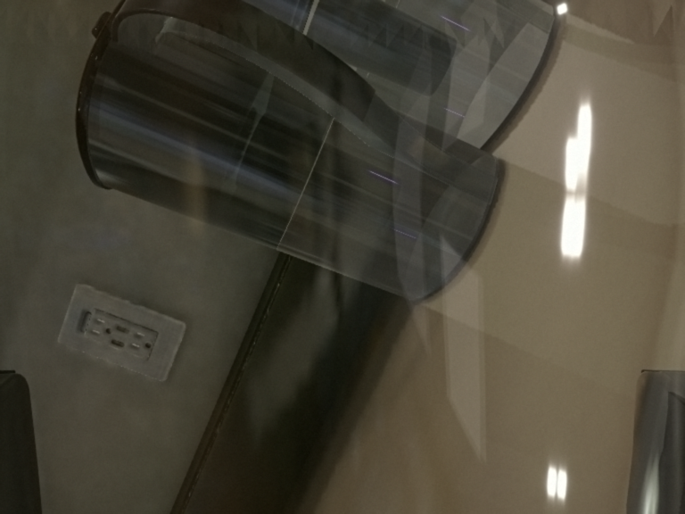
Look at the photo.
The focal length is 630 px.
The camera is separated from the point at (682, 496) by 5.9 cm.
